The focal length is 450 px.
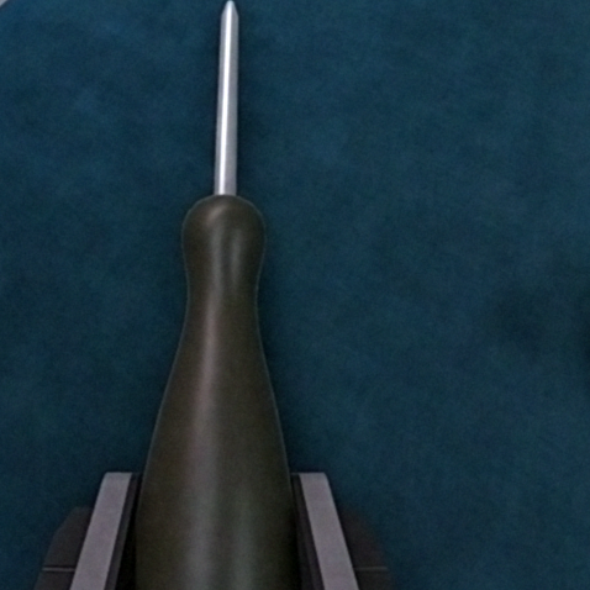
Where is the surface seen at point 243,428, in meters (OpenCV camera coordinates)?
(-0.012, 0.022, 0.092)

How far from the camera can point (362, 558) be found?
0.10 meters

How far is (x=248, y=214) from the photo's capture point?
106 millimetres

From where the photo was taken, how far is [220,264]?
10.2cm

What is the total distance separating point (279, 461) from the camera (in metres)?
0.10

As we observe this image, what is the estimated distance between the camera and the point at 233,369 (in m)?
0.10

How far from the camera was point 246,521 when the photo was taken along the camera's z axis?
0.09 m

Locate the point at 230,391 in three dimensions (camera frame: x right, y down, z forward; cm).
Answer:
(-1.5, 1.6, 9.4)

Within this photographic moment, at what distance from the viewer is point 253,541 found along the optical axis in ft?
0.29

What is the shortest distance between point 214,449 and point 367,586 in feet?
0.10

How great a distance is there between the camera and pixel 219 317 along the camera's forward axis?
99mm

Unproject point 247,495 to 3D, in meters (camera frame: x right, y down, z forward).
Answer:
(-0.011, 0.031, 0.089)

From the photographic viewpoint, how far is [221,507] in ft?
0.28

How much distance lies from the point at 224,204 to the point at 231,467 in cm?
5.2
